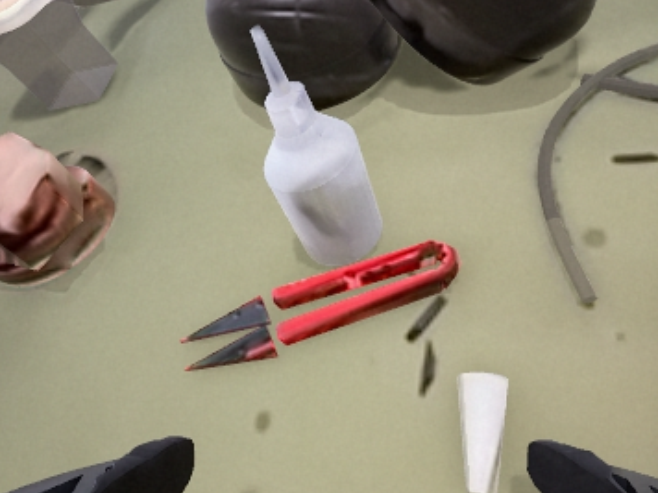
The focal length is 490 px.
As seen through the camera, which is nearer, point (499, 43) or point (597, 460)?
point (597, 460)

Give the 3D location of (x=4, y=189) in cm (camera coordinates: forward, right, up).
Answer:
(22.2, -14.4, 2.5)

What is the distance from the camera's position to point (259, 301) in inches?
7.85

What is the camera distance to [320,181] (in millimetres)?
162

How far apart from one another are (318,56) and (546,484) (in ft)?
0.616

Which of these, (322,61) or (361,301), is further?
(322,61)

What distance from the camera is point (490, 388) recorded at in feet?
0.472

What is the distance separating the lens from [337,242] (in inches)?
7.36

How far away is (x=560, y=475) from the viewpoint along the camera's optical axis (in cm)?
9.8

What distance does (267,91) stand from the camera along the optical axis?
0.791 ft

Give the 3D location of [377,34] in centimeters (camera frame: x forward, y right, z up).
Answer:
(23.6, 2.4, 10.2)

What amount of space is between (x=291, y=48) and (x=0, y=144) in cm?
14.9

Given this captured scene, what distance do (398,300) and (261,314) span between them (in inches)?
2.21

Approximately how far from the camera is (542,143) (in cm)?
20.0

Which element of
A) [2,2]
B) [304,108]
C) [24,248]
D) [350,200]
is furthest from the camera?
[2,2]

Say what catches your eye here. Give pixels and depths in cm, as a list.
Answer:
- red thread snips [387, 294]: 17.9 cm
- small white tapered strip [479, 442]: 13.9 cm
- white glue bottle [342, 192]: 16.9 cm
- shoelace [636, 58]: 21.0 cm

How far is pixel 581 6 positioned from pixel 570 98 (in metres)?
0.037

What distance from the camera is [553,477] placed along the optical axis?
0.331ft
